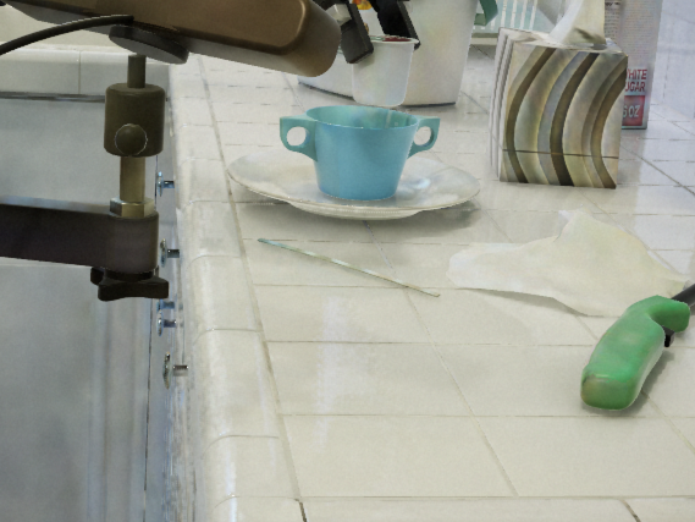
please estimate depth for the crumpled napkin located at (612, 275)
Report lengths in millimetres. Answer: The range from the camera to the crumpled napkin located at (612, 275) is 968 mm.
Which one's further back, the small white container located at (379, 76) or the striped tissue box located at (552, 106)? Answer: Of the two, the small white container located at (379, 76) and the striped tissue box located at (552, 106), the farther is the striped tissue box.
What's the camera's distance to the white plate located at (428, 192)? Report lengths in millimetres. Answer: The white plate located at (428, 192) is at a depth of 1198 mm.
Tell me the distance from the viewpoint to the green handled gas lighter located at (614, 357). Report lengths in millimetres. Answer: The green handled gas lighter located at (614, 357) is at a depth of 795 mm.
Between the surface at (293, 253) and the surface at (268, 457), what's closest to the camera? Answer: In this photo, of the surface at (293, 253) and the surface at (268, 457), the one closer to the camera is the surface at (268, 457).
